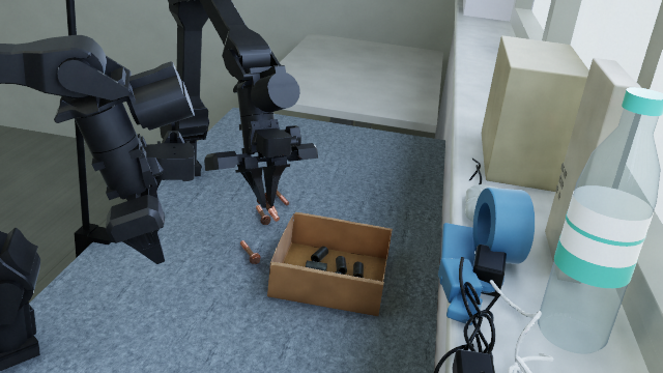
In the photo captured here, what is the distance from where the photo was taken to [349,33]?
2.956m

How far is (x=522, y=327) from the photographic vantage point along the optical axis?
59.4 cm

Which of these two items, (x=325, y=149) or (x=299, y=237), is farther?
(x=325, y=149)

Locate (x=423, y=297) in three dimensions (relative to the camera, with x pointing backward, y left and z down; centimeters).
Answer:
(-109.0, -15.3, 18.6)

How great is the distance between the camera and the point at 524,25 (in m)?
1.726

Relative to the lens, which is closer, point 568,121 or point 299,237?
point 568,121

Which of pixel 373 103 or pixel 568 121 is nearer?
pixel 568 121

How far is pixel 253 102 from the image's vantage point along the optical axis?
1.050 m

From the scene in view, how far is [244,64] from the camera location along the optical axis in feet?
3.493

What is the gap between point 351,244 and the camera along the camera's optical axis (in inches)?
46.60

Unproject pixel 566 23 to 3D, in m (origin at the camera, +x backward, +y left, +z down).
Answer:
(-1.316, -0.474, -0.330)

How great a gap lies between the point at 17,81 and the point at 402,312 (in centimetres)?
65.1

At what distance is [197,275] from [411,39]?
2.086 metres

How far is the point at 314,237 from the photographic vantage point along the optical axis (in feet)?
3.907

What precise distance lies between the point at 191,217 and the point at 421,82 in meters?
1.330

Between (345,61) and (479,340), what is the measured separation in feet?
6.796

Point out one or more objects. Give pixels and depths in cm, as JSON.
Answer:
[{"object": "blue ring", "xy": [505, 222], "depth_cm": 64.7}, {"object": "brown box", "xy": [294, 279], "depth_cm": 102.2}]

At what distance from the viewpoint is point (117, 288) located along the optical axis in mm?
1029
